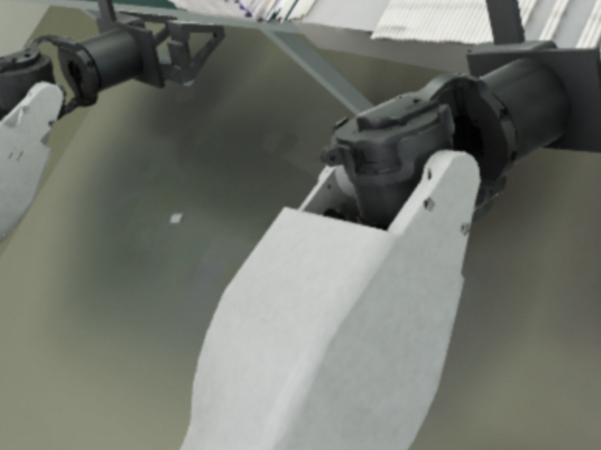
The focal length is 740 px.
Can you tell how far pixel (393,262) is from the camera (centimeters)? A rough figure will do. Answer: 35 cm from the camera.
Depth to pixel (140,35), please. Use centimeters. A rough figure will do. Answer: Its depth is about 81 cm.
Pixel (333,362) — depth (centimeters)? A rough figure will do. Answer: I'd estimate 34 cm.
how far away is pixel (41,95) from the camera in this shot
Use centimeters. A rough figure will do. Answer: Close to 75 cm.
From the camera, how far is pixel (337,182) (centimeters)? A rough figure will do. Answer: Pixel (337,182) sits about 42 cm away.
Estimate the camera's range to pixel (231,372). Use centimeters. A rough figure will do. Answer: That's 37 cm.
